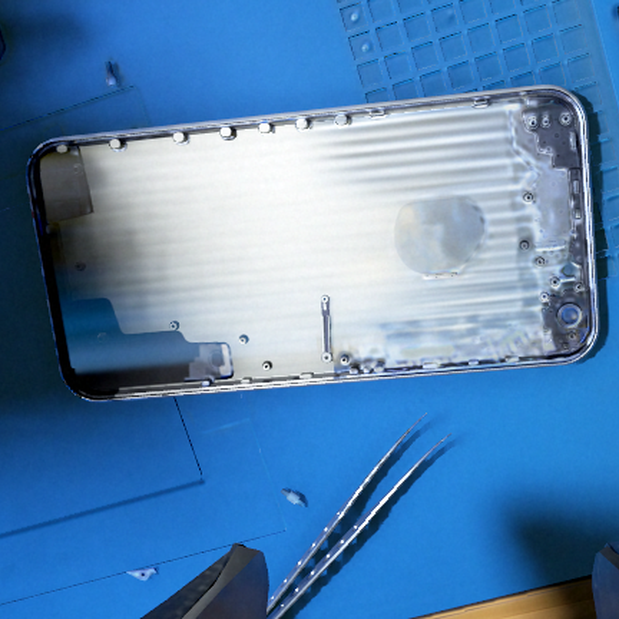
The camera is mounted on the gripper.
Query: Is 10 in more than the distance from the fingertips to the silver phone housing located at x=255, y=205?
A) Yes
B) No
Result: A
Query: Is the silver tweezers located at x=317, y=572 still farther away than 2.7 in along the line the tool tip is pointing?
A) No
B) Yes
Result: A
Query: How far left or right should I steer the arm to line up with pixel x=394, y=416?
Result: Left 0.2 in.
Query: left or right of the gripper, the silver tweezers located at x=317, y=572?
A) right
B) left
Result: B
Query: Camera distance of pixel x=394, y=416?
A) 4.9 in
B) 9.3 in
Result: B
